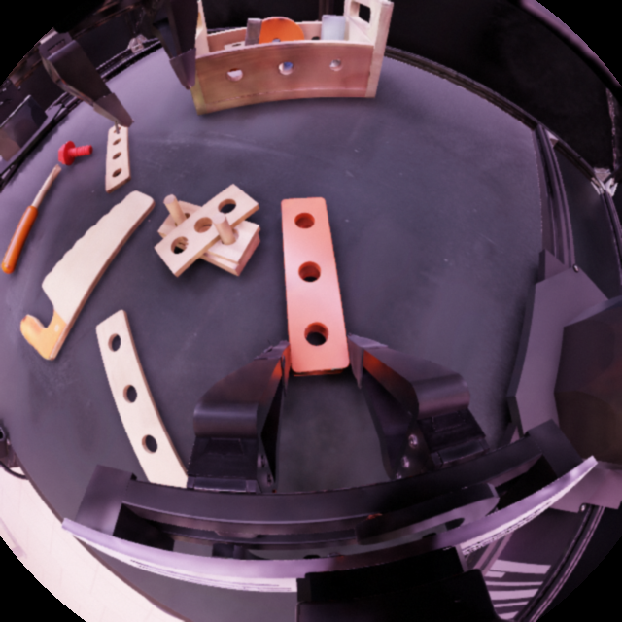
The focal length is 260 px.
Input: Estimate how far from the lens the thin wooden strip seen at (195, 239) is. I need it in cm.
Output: 15.0 cm
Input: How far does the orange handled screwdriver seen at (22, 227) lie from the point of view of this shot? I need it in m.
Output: 0.163 m
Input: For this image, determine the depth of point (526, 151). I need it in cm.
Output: 23.4 cm
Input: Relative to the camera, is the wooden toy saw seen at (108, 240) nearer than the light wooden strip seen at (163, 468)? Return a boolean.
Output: false
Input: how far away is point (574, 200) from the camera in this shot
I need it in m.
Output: 0.217 m
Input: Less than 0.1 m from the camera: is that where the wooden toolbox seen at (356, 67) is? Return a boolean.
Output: false
